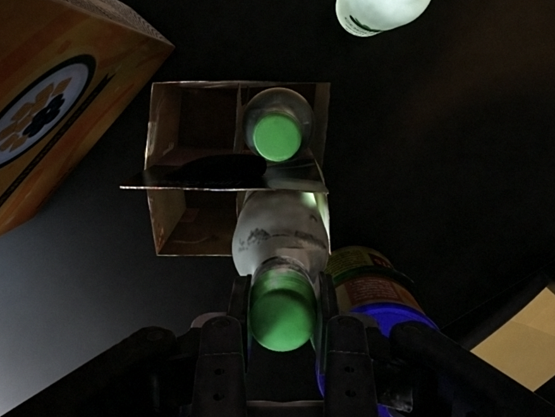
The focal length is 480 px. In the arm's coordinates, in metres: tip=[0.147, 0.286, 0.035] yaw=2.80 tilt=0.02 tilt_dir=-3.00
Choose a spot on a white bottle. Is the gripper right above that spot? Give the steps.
White bottle: pixel (373, 4)
Spot straight below the gripper: (280, 288)
Error right in the image ≈ 0.059 m
Error up in the image ≈ 0.128 m
Image right, in the arm's axes = (cos(yaw), sin(yaw)) = (cos(2.80), sin(2.80)) = (-0.942, 0.335)
Image up, in the arm's axes = (-sin(yaw), cos(yaw)) = (-0.335, -0.942)
Move = error right · image right + error up · image up = 0.059 · (-0.942, 0.335) + 0.128 · (-0.335, -0.942) = (-0.098, -0.101) m
Goal = tip + move = (0.147, 0.286) + (-0.098, -0.101) = (0.049, 0.185) m
Distance to move = √((-0.098)² + (-0.101)²) = 0.141 m
Lined up (within 0.02 m)? 0.141 ≥ 0.02, so no
